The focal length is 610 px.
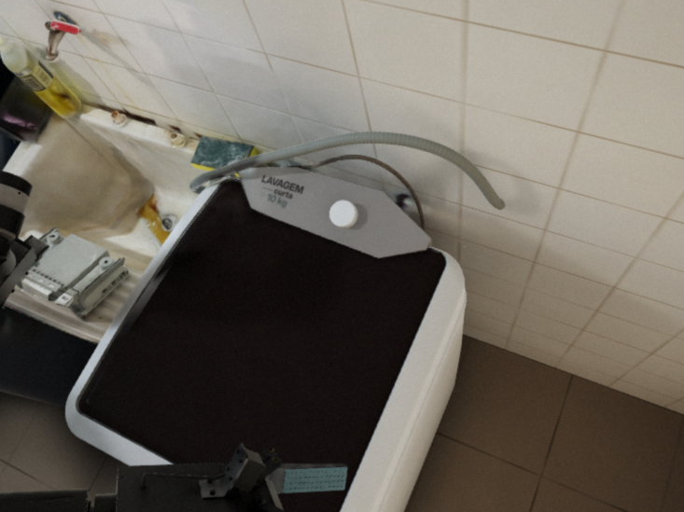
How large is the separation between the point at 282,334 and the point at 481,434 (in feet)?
3.423

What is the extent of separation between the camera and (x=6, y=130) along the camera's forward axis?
1.312 m

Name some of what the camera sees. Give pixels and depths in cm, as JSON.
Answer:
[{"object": "washing machine", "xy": [382, 226], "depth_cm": 98.4}, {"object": "yellow detergent bottle", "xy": [41, 84], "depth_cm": 126.7}, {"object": "grey drain hose", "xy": [287, 152], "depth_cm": 95.9}, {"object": "metal tap", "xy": [56, 34], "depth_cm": 105.7}, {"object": "grey plastic tray", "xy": [77, 283], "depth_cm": 123.7}]

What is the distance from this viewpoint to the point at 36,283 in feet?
4.021

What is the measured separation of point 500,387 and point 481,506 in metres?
0.340

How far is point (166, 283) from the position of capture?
102.6 centimetres

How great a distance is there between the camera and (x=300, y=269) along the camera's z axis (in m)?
0.994

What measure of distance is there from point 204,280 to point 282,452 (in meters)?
0.310

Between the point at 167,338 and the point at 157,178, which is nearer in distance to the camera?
the point at 167,338

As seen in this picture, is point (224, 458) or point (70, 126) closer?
point (224, 458)

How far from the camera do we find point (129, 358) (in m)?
0.985

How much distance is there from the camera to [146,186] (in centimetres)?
160.4

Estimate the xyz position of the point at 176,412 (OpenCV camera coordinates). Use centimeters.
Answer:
(-25.3, 24.0, 93.8)

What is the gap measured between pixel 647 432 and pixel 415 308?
3.771ft

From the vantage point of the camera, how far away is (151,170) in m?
1.495

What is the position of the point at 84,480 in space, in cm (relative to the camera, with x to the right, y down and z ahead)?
(-81.0, 70.7, 192.6)

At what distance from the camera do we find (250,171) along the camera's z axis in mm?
1063
